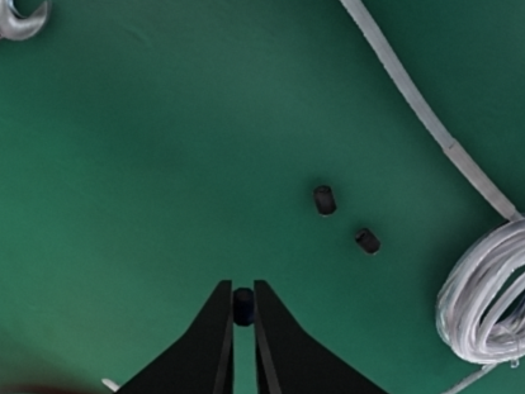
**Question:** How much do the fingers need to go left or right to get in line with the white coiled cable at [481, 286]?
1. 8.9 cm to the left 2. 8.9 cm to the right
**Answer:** 2.

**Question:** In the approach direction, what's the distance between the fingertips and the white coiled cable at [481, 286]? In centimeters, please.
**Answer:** 2.3 cm

